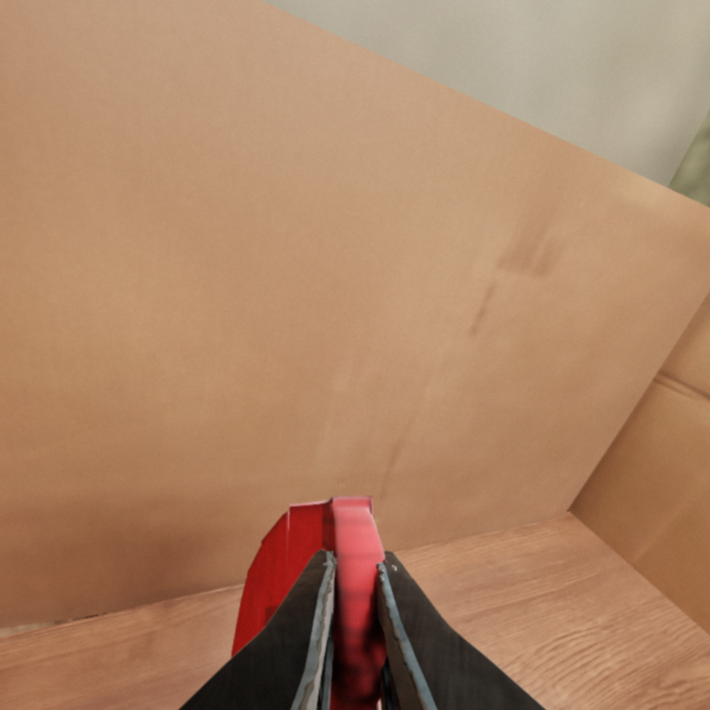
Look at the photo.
Which one is more in the foreground, the surface at (501, 165) or the surface at (448, 369)?
The surface at (501, 165)
Which one is more in the foreground, the surface at (661, 12) or the surface at (441, 186)?
The surface at (441, 186)
Which one is more in the foreground, the surface at (593, 96) or the surface at (278, 403)?
The surface at (278, 403)
